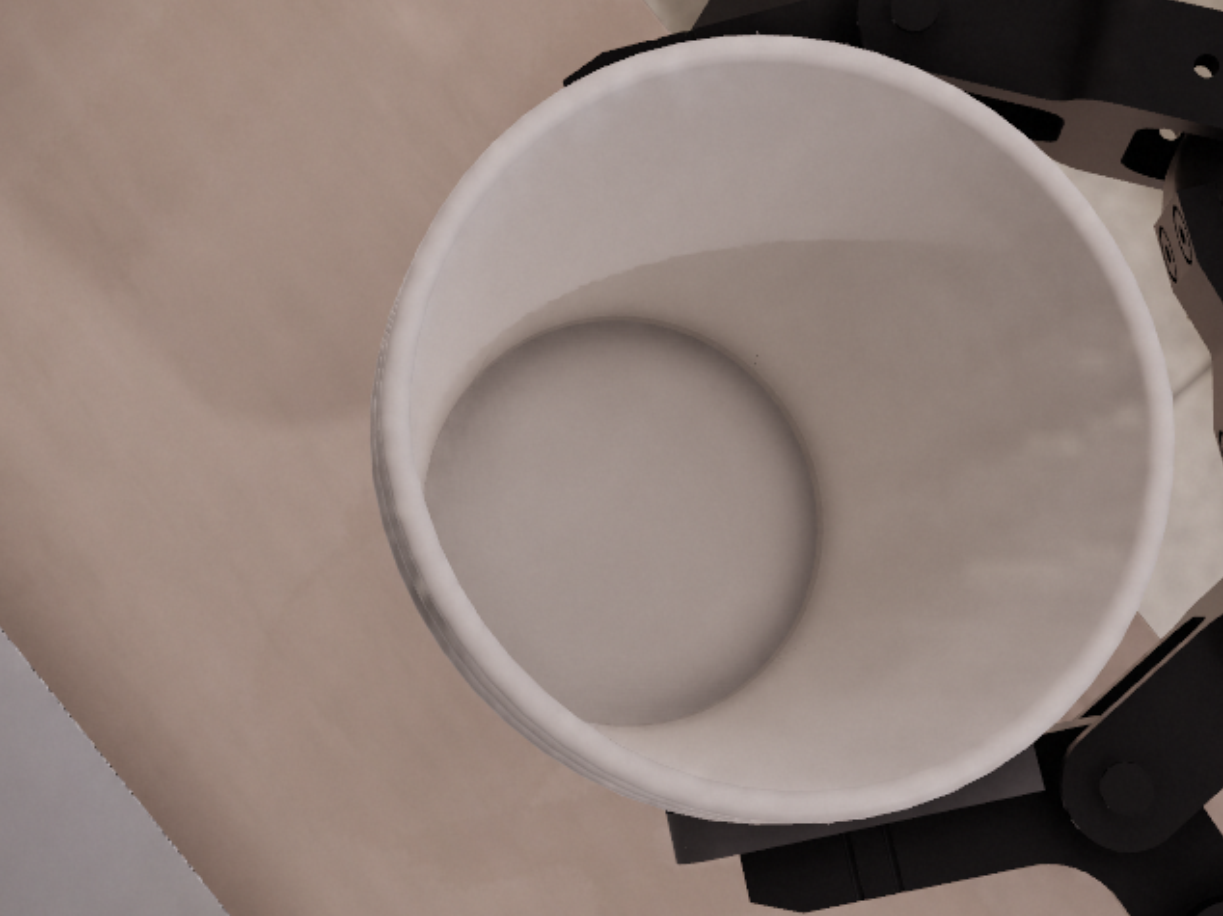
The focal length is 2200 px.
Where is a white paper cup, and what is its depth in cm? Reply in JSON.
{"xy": [834, 475], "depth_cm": 27.6}
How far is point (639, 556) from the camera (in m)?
0.277
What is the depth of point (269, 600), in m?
0.356
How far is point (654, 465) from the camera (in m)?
0.280
